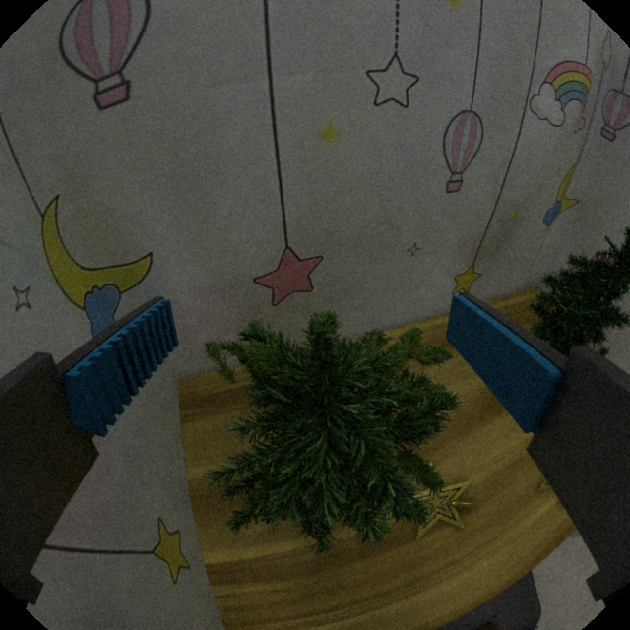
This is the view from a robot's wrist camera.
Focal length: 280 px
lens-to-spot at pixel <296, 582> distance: 30.3 centimetres.
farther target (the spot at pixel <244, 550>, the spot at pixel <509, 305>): The spot at pixel <509, 305>.
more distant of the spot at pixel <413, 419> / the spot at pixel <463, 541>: The spot at pixel <463, 541>.
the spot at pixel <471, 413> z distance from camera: 48.3 centimetres.
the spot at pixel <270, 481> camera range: 22.8 centimetres.
